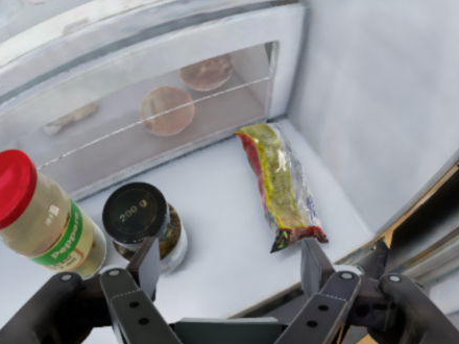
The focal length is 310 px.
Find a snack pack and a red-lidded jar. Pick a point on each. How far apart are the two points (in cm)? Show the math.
Snack pack: at (270, 171), depth ≈ 33.8 cm
Red-lidded jar: at (47, 219), depth ≈ 21.3 cm
Difference across the image ≈ 19.2 cm
Depth difference = 33.8 − 21.3 = 12.5 cm
Total distance = √(difference across the image² + depth difference²) = √(19.2² + 12.5²) = 22.9 cm
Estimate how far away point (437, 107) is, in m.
0.186
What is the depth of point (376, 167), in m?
0.286
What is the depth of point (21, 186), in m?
0.183
